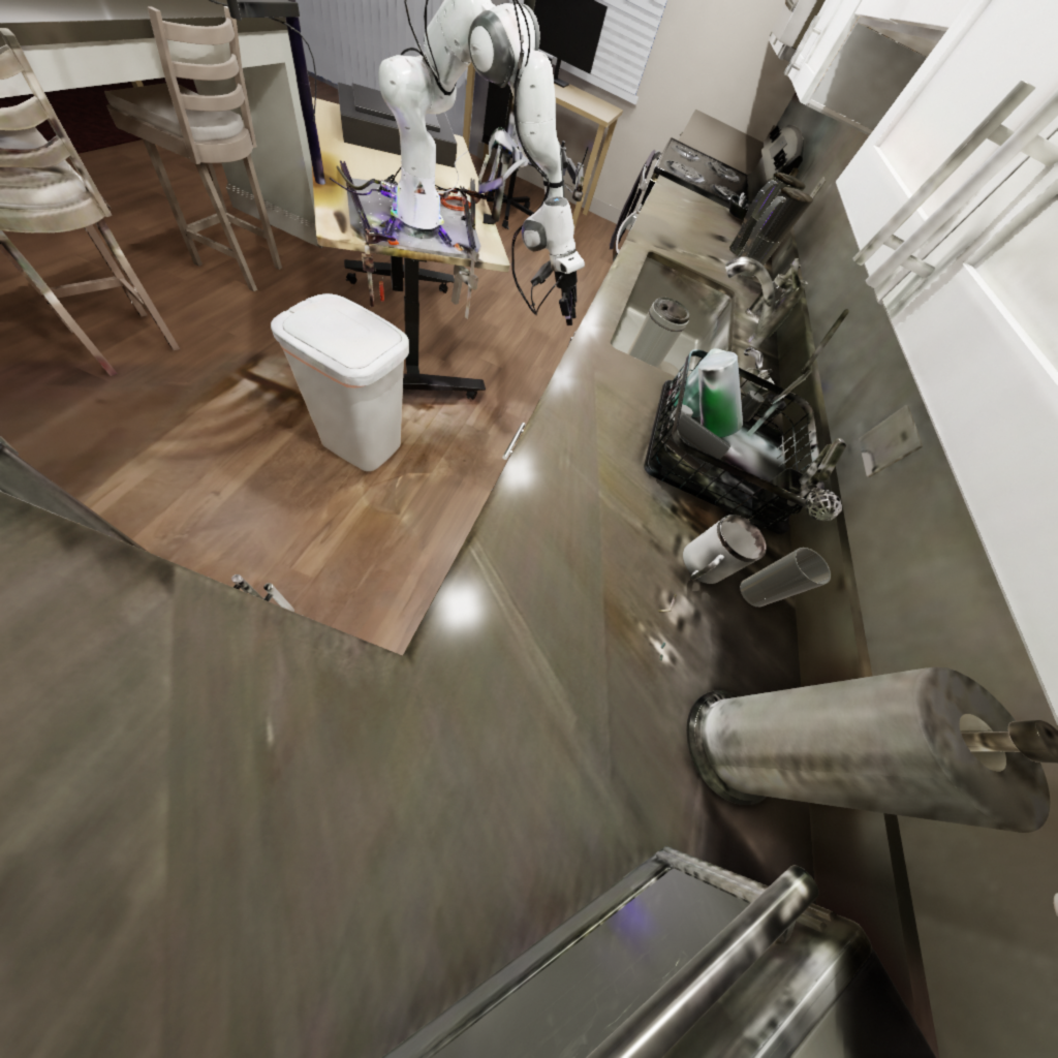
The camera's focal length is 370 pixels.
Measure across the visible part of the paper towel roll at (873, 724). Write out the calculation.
Physical span ≈ 13.1 cm
Edges: (865, 809), (878, 675)
Apparent span = √((878 − 865)² + (809 − 675)²) = 135 px
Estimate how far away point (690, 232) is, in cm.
162.4
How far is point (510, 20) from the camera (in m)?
0.88
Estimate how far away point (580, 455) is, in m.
0.79
